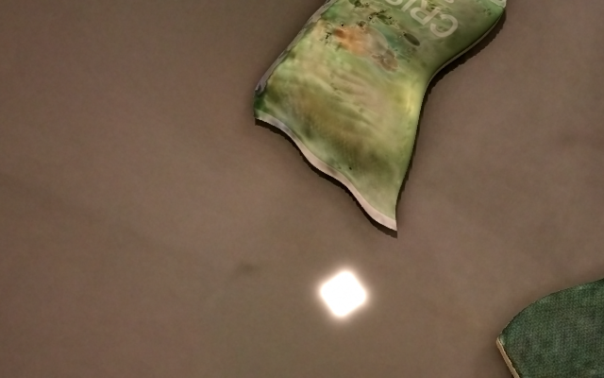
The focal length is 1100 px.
the green snack bag @ (x=370, y=125) distance to camera	849 mm
the point at (x=340, y=102) depth value	854 mm
depth at the point at (x=304, y=77)	862 mm
the point at (x=493, y=19) depth estimate	866 mm
the point at (x=299, y=71) distance to camera	864 mm
the point at (x=340, y=102) distance from the point at (x=304, y=77)	35 mm
range the point at (x=493, y=19) to the green snack bag @ (x=370, y=125)	130 mm
distance between the point at (x=413, y=29) and the point at (x=359, y=63)	51 mm
